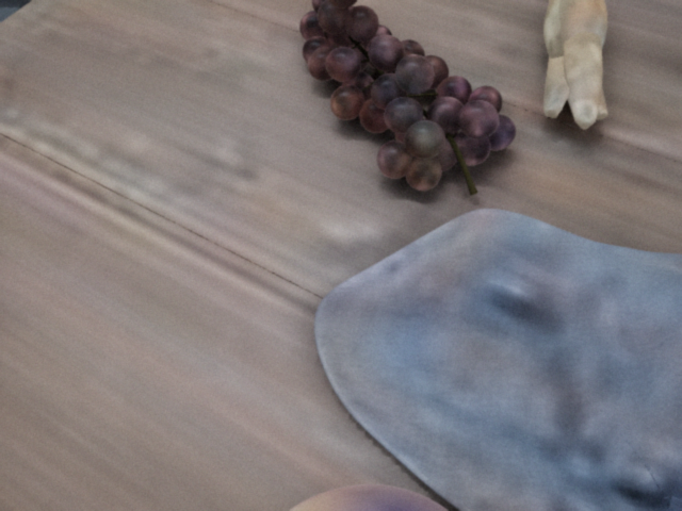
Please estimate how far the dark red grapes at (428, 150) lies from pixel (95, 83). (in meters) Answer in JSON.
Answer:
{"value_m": 0.205}
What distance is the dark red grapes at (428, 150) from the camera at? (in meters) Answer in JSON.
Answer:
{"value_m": 0.271}
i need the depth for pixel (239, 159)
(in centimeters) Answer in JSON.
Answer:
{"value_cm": 31.0}
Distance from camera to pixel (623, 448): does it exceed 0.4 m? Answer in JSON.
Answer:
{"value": false}
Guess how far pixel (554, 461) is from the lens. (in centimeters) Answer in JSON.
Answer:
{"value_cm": 20.8}
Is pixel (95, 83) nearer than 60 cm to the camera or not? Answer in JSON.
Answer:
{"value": true}
